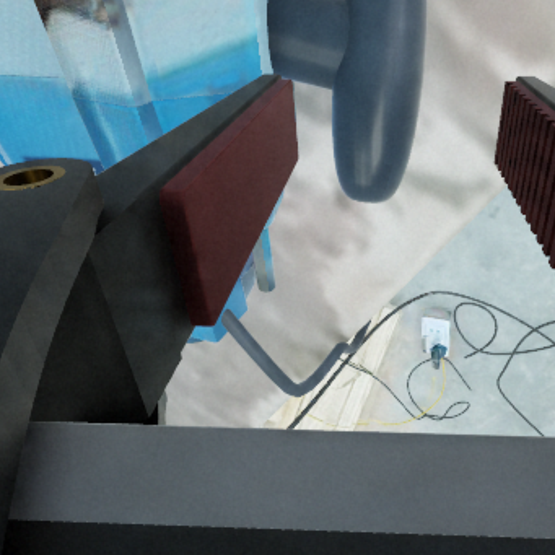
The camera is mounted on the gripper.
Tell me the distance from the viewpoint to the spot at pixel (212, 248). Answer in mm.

67 mm

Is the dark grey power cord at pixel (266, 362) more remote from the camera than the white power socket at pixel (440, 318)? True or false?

false

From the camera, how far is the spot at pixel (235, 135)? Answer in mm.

74 mm

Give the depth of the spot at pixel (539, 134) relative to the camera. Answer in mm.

76 mm

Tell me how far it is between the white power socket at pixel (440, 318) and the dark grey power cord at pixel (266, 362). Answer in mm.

1005 mm

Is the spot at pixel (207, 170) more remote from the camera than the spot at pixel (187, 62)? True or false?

false

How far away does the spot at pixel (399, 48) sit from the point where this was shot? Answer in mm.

141 mm

